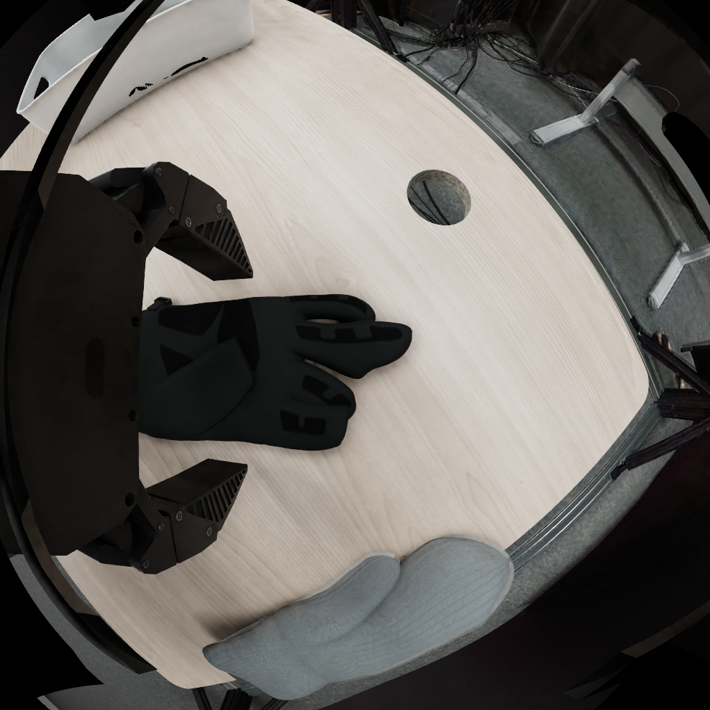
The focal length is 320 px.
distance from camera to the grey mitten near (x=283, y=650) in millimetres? 165 millimeters
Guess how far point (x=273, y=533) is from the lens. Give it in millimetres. 199 millimeters
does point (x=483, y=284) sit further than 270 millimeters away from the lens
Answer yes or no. no
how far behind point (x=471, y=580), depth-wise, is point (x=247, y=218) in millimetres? 41 millimeters
